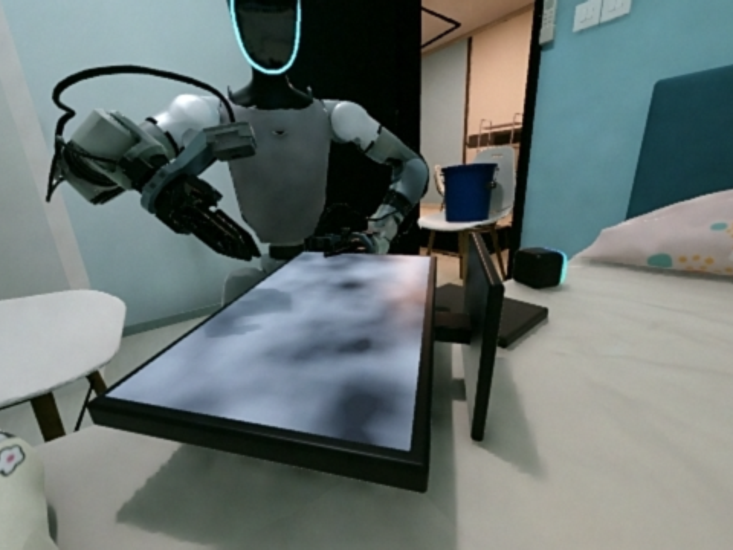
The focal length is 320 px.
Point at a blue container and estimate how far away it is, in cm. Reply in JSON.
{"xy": [471, 179], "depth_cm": 162.2}
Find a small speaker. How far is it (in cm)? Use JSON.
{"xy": [545, 275], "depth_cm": 64.1}
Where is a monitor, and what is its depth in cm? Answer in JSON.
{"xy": [324, 339], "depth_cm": 30.2}
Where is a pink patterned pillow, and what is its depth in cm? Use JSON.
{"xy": [723, 236], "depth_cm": 63.8}
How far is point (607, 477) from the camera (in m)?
0.259
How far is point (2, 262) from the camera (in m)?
0.967
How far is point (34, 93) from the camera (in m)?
1.217
